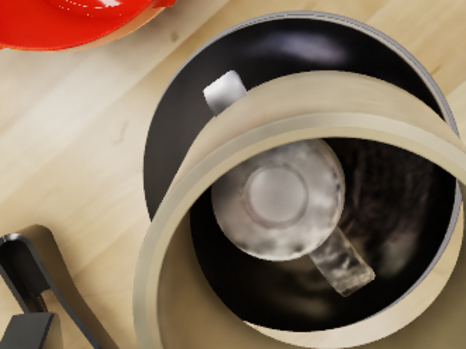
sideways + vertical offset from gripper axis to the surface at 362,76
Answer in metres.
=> 0.007 metres to the right and 0.029 metres up.
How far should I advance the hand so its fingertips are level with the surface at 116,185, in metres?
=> 0.272 metres.
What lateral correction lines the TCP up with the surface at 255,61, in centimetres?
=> 1.4 centimetres to the left.
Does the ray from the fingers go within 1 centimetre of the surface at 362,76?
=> No.
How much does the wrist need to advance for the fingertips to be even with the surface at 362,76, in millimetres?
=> 41 millimetres.
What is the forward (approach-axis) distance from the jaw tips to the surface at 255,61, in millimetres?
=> 50 millimetres.
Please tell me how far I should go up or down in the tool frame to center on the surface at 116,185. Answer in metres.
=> 0.107 metres down.
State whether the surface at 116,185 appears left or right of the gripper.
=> Left.
